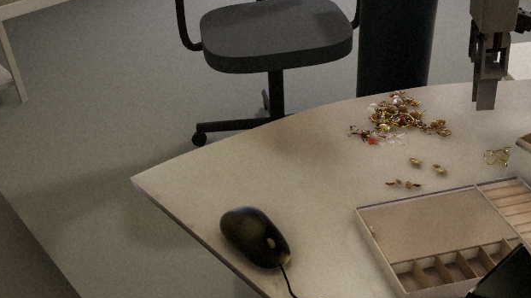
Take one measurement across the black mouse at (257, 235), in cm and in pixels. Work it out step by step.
True span ≈ 5.4 cm
Endpoints: (239, 253), (272, 221)
Apparent span = √((272 - 239)² + (253 - 221)²) = 46 px
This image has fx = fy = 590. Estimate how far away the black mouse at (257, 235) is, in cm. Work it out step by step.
Distance = focal length × true span / apparent span = 590 × 5.4 / 46 = 69.3 cm
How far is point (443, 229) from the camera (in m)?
0.688
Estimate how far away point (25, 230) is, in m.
2.006
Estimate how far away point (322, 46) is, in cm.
177.8
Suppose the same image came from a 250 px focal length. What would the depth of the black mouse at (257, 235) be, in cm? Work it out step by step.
Distance = focal length × true span / apparent span = 250 × 5.4 / 46 = 29.3 cm
